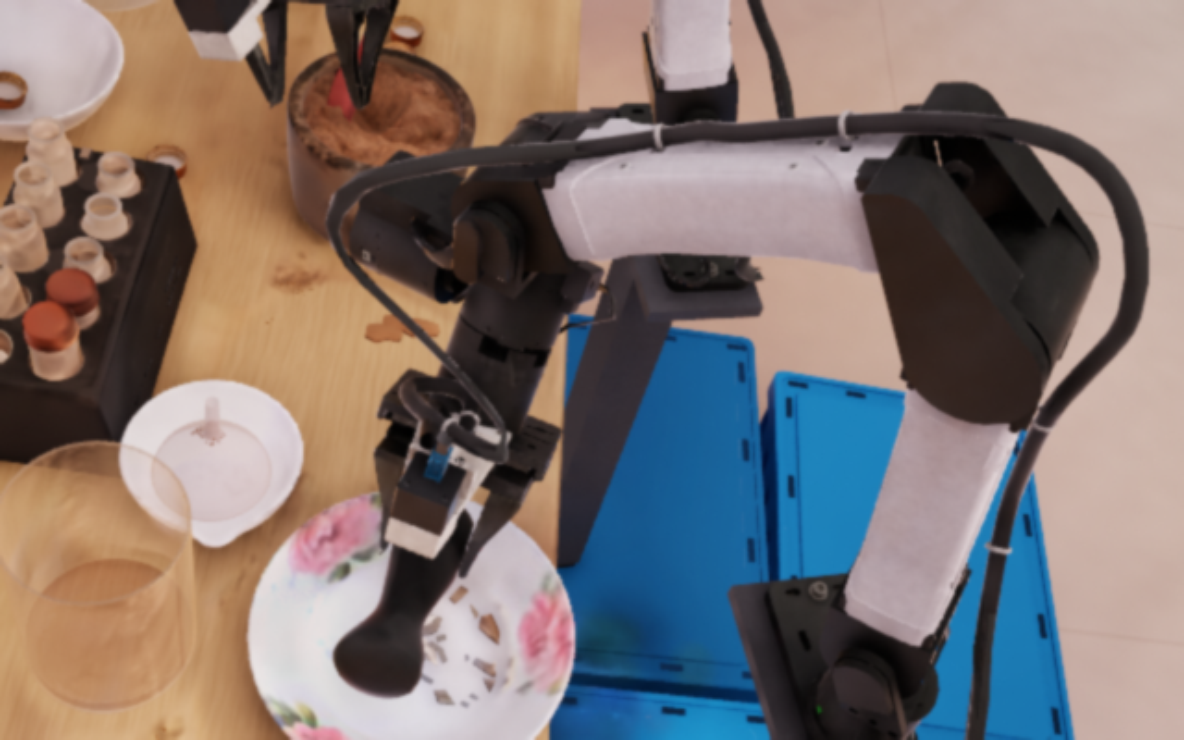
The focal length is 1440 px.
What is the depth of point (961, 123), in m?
0.598
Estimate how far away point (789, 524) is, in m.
1.727
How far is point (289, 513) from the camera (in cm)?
95.6
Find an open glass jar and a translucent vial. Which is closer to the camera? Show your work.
Open glass jar: pixel (74, 533), depth ~ 85.9 cm
Translucent vial: pixel (45, 150), depth ~ 95.1 cm
Depths: 85.9 < 95.1
Answer: open glass jar
